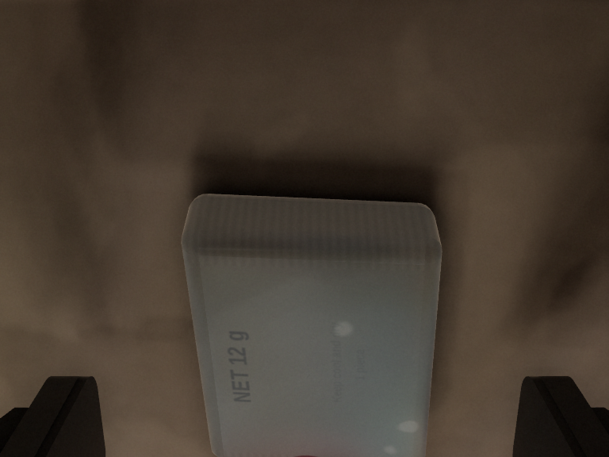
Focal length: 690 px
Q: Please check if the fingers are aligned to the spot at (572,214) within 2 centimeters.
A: nope
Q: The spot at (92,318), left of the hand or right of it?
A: Left, no doubt.
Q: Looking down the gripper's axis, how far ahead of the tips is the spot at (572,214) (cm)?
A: 0.6 centimeters forward.
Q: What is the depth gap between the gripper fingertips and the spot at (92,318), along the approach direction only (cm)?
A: 1.4 centimeters forward.
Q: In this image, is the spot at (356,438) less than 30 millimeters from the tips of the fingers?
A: yep
